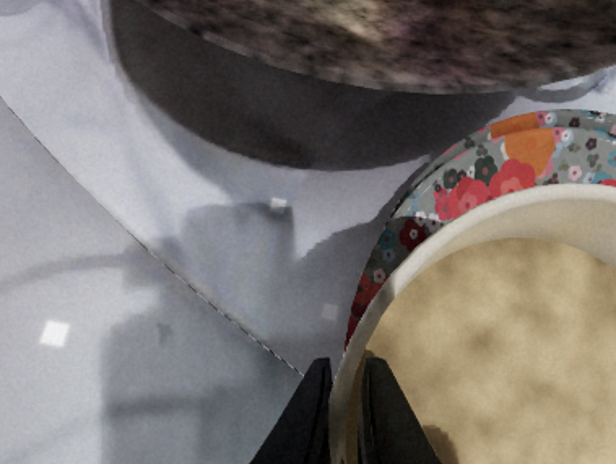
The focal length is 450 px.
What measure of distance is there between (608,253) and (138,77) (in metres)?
0.204

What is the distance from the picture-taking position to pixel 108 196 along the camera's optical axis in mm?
208

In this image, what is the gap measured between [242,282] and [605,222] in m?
0.147

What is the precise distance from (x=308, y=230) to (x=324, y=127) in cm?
5.1

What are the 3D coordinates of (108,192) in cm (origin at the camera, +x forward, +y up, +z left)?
(20.8, 1.9, 8.9)

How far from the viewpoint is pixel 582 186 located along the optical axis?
0.085 metres

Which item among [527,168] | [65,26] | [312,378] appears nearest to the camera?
[312,378]

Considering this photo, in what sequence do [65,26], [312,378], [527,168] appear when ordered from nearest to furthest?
[312,378], [527,168], [65,26]

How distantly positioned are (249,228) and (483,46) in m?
0.128

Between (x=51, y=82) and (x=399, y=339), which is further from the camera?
(x=51, y=82)

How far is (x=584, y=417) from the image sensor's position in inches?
4.04

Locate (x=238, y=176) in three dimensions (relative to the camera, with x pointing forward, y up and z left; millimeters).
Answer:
(212, 27, 32)

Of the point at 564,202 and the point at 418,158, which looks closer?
the point at 564,202

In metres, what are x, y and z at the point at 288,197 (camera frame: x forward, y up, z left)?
(0.212, 0.017, 0.009)

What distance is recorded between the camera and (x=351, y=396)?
0.103 m

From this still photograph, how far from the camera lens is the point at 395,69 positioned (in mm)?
106

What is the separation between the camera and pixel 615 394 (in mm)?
104

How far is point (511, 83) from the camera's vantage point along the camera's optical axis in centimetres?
10.0

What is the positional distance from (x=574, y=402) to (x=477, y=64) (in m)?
0.083

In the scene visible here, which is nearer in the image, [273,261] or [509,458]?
[509,458]

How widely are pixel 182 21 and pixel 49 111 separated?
14.5cm

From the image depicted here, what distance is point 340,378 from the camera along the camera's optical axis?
0.078m

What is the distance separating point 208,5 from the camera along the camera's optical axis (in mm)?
110
